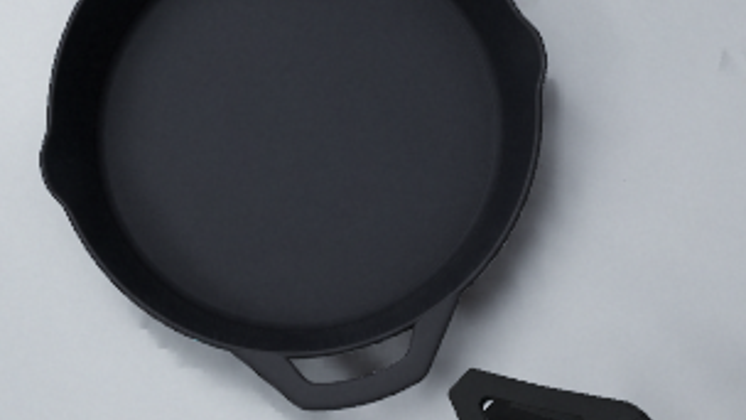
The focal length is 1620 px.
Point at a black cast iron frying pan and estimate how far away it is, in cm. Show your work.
Location: (293, 175)
Endpoints: (76, 1), (541, 141)
Apparent size = sqrt((541 - 76)^2 + (141 - 1)^2) = 486 px
True size ≈ 22.0 cm
Distance = focal length * true size / apparent size = 1620 * 22.0 / 486 = 73.3 cm
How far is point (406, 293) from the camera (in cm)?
74.3
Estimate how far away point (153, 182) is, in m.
0.75
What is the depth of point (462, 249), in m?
0.74
